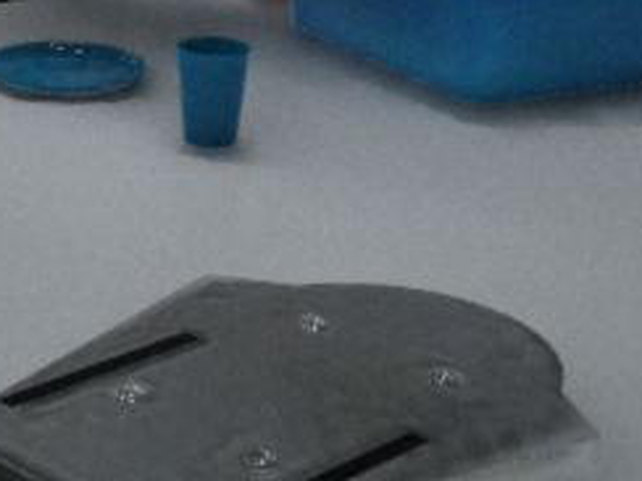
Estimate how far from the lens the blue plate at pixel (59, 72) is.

111.5 cm from the camera.

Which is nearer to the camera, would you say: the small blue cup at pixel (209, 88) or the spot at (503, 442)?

The closer one is the spot at (503, 442).

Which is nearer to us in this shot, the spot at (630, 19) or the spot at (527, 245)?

I'd say the spot at (527, 245).

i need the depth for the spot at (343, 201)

I'd estimate 93.6 cm.

